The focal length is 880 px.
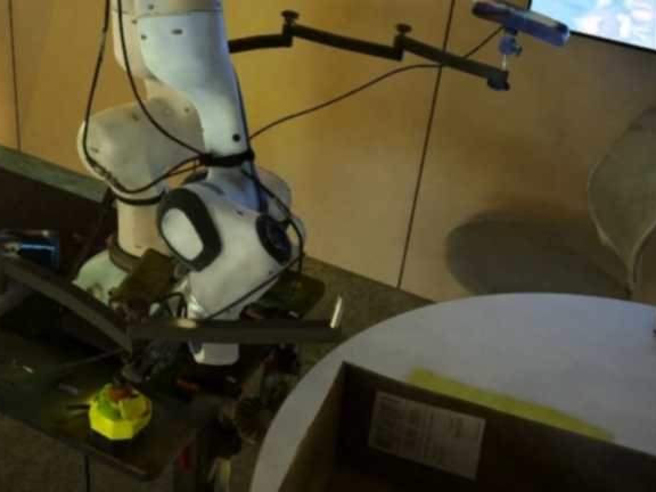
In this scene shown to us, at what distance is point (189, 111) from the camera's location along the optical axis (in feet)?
4.377

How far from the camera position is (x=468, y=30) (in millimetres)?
2687

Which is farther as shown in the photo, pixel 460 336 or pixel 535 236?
pixel 535 236

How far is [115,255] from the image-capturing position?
1.437 m

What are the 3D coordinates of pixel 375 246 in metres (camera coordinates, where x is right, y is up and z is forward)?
(0.169, -0.002, 3.165)

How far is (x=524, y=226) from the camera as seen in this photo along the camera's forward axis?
8.944 feet

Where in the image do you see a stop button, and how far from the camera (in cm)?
(116, 418), 125.9 cm

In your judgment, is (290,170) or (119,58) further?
(290,170)

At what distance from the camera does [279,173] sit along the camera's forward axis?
10.562ft

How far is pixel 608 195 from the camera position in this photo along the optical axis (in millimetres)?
2495

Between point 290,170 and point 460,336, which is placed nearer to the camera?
point 460,336

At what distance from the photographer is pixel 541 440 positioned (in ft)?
3.752

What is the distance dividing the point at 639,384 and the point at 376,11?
1.565 metres

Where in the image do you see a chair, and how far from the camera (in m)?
(618, 205), 2.475 m

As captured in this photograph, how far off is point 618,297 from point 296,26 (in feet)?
4.068

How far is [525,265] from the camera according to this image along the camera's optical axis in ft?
8.209

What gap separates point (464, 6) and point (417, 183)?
61.5 centimetres

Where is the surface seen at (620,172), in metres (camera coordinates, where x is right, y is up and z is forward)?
(0.816, 0.205, 2.480)

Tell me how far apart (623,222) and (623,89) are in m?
0.401
